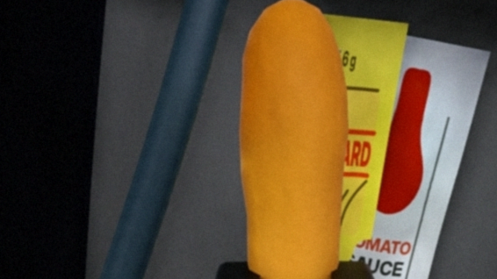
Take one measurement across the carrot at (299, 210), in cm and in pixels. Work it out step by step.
Physical size ≈ 1.4 cm
Opposite edges: (245, 210), (341, 210)
Size in the image = 341 - 245 = 96 px
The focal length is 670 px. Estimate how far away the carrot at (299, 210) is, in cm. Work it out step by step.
Distance = focal length × physical size / size in the image = 670 × 1.4 / 96 = 9.8 cm
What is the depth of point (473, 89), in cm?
16.6
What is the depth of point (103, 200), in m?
0.179
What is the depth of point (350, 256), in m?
0.180
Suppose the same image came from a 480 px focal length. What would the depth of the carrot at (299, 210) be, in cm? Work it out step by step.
Distance = focal length × physical size / size in the image = 480 × 1.4 / 96 = 7.0 cm
